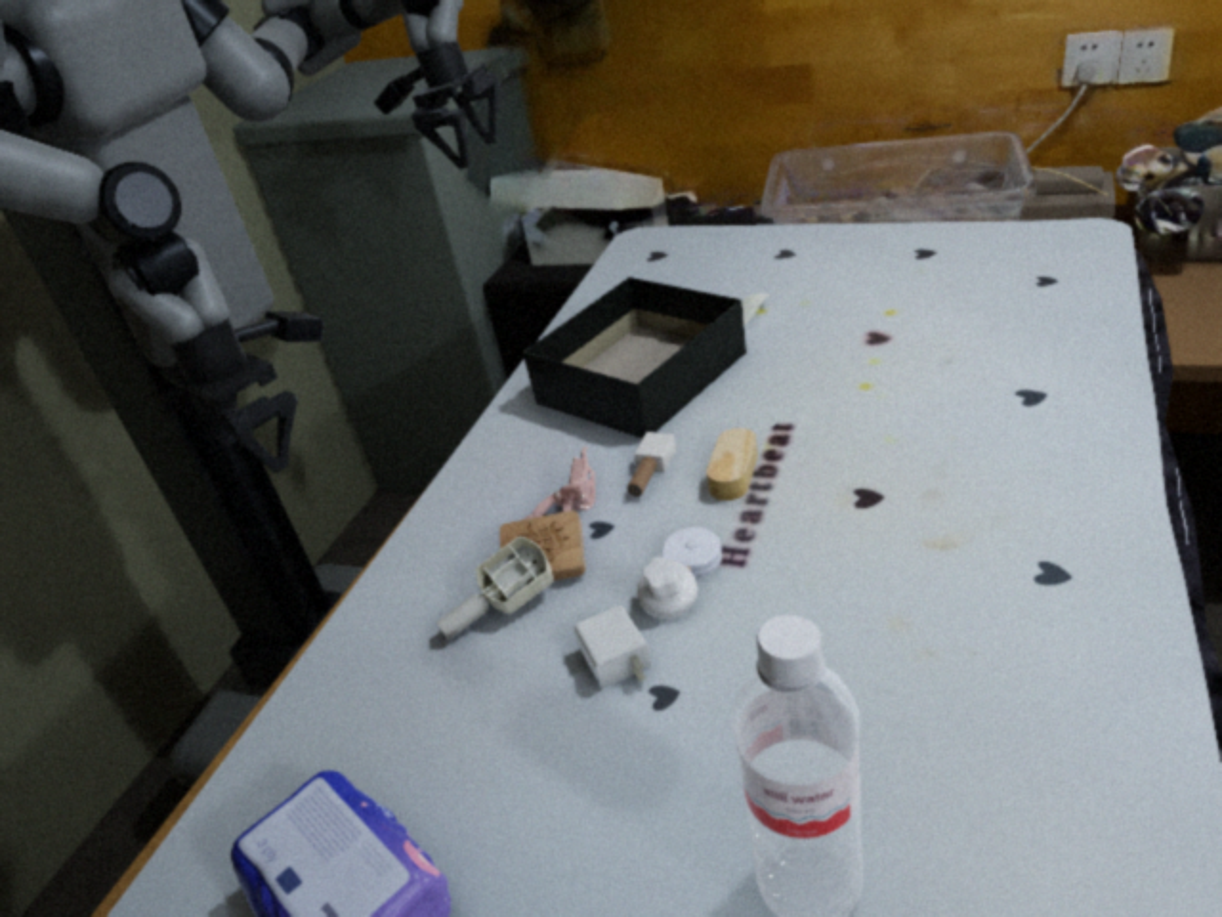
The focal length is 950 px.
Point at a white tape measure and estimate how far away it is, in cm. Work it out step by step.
Location: (690, 545)
Edges: (671, 535), (719, 564)
Size in the image = √((719 − 671)² + (564 − 535)²) = 56 px
Actual size ≈ 5.1 cm
Distance from the camera = focal length × actual size ÷ size in the image = 950 × 5.1 ÷ 56 = 86.5 cm
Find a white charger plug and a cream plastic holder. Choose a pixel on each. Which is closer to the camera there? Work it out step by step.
White charger plug: at (596, 637), depth ≈ 74.3 cm
Cream plastic holder: at (508, 564), depth ≈ 82.0 cm
Depths: 74.3 < 82.0
Closer to the camera: white charger plug
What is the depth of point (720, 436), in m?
0.94
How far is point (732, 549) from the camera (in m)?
0.84
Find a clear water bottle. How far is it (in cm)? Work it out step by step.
Location: (825, 862)
Edges: (744, 794), (860, 791)
Size in the image = √((860 − 744)² + (794 − 791)²) = 116 px
Actual size ≈ 6.1 cm
Distance from the camera = focal length × actual size ÷ size in the image = 950 × 6.1 ÷ 116 = 50.0 cm
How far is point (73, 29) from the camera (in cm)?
90.8
